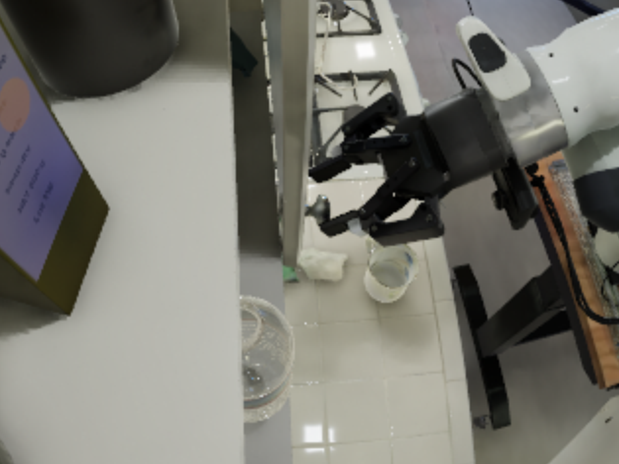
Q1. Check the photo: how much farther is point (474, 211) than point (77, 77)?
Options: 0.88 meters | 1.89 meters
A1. 1.89 meters

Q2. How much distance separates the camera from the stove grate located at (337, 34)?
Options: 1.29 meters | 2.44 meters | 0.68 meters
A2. 1.29 meters

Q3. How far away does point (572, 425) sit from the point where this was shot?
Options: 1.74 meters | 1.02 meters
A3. 1.74 meters

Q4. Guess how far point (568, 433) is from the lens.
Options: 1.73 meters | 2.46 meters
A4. 1.73 meters

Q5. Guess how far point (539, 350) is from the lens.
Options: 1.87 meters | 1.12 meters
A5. 1.87 meters

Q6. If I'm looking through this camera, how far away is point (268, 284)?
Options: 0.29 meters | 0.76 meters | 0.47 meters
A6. 0.47 meters

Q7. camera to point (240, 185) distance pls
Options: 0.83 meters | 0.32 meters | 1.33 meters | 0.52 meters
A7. 0.52 meters

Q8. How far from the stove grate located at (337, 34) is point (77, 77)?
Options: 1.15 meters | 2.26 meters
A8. 1.15 meters

